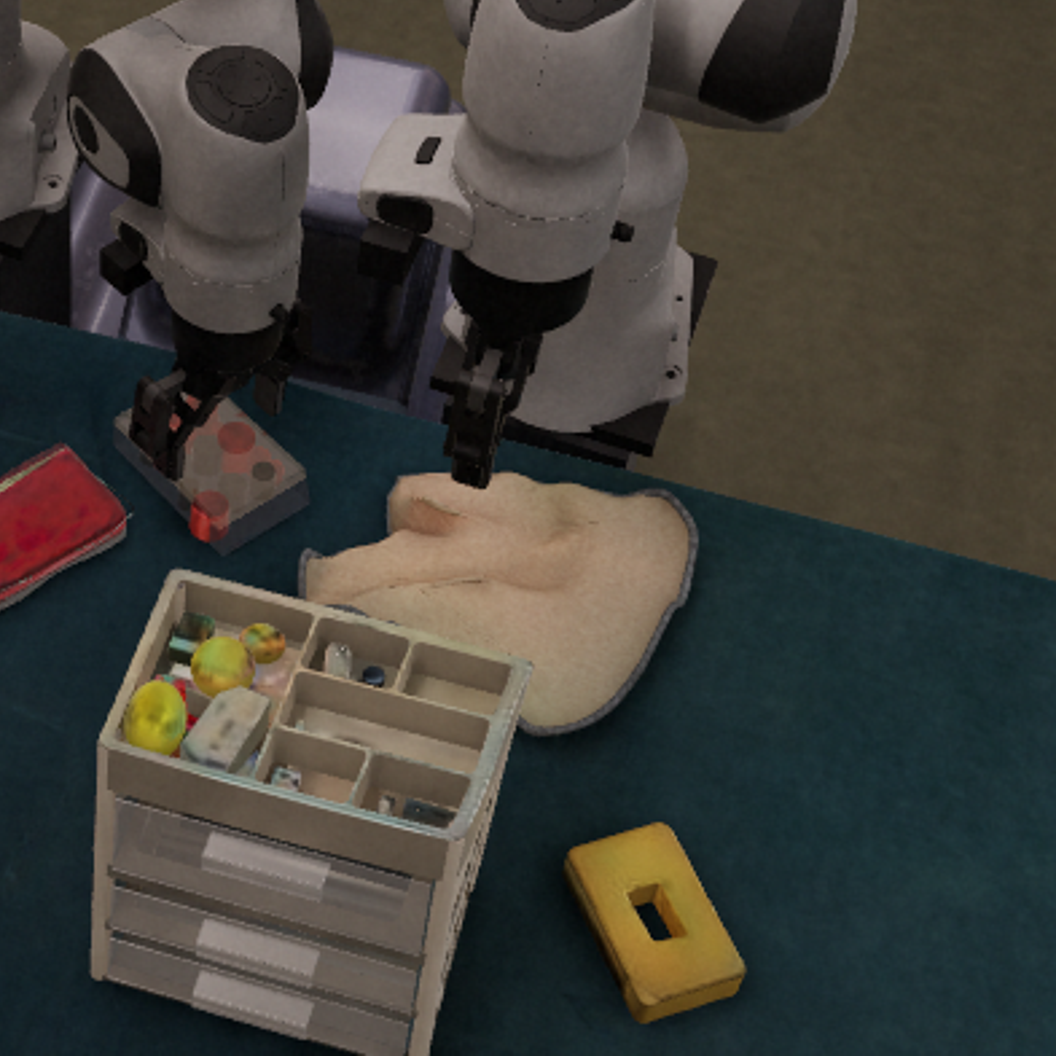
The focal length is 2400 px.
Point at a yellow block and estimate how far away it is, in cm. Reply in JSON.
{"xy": [619, 936], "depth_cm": 147.0}
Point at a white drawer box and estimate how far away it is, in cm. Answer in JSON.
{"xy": [202, 847], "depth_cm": 132.1}
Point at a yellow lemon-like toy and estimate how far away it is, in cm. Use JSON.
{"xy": [157, 732], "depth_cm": 127.9}
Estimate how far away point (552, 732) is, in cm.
157.3
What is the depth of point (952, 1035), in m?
1.464
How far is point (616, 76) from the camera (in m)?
1.126
